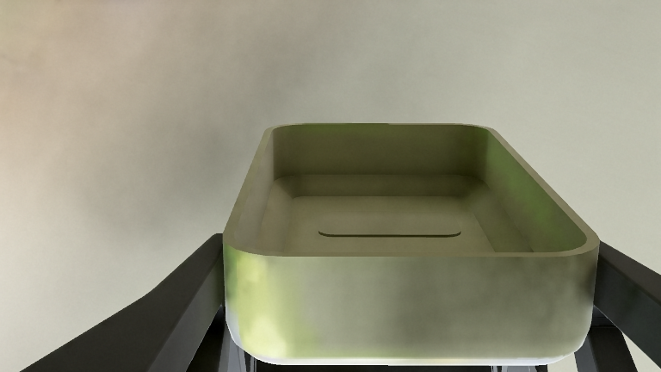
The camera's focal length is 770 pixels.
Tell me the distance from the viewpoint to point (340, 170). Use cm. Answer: 23.3
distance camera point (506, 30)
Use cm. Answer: 73.6
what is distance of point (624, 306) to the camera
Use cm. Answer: 12.4
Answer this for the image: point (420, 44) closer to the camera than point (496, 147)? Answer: No
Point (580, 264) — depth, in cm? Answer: 12.8
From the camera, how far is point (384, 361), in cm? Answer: 13.3
